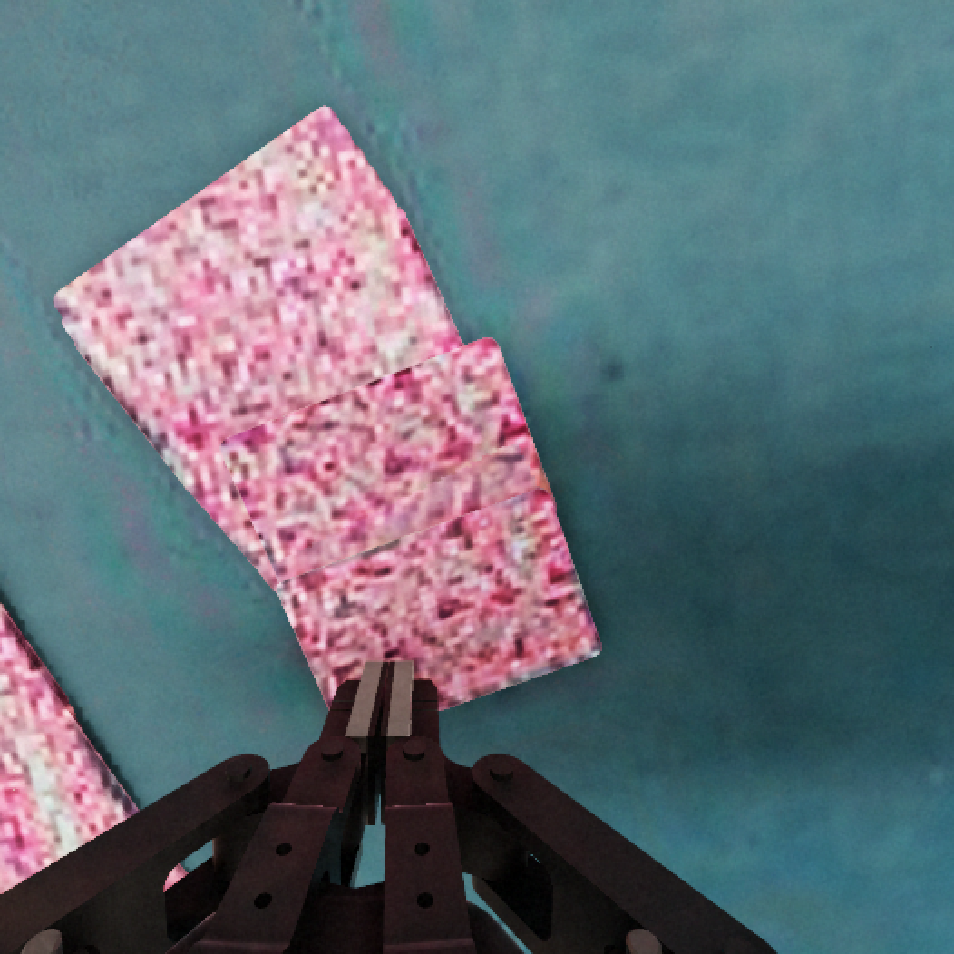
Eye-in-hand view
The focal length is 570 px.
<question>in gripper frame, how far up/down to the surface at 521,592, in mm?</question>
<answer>up: 26</answer>
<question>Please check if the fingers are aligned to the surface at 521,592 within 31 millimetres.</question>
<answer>No</answer>
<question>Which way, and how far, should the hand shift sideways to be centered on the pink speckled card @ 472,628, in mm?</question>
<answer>right: 25</answer>
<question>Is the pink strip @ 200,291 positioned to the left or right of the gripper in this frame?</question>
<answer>left</answer>
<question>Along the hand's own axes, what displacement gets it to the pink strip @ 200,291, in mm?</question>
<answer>left: 53, then up: 115, then forward: 16</answer>
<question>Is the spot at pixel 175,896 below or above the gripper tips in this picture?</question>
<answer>Below</answer>
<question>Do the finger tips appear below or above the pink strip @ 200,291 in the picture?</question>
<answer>Below</answer>
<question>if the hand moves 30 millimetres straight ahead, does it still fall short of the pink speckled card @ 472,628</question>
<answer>No</answer>
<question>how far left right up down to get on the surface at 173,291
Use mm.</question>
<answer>left: 61, then up: 115</answer>
